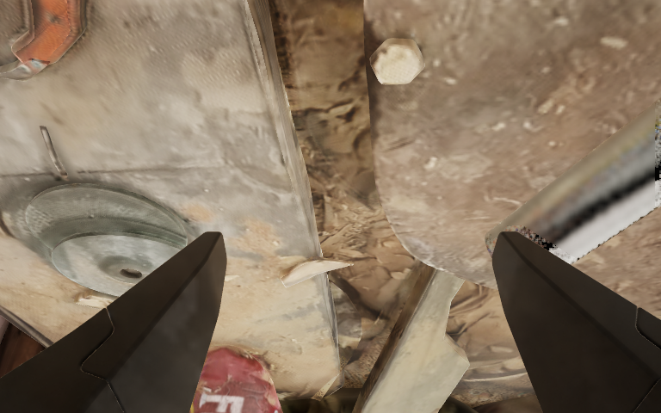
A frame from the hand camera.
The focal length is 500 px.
Is the wood shaving seen at (x=316, y=265) left or right of the robot hand? -> Left.
In the approach direction, what's the distance between the fingertips and the nail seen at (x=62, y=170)? -> Approx. 208 millimetres.
How much more forward travel do the fingers need to be level with the grey-green metal wheel seen at (x=125, y=212)? -> Approx. 215 millimetres.
Please identify which of the small pale wood chip and the orange handled curved knife is closest to the gripper fingertips. -> The small pale wood chip.
After going 500 millimetres forward, am I still short of the wood shaving seen at (x=316, y=265)? -> No.
How long is a straight line from the fingertips to the point at (x=541, y=102)? -> Approx. 118 millimetres.
Which sits nearest the claw tips: the point at (x=130, y=9) or the point at (x=5, y=177)? -> The point at (x=130, y=9).
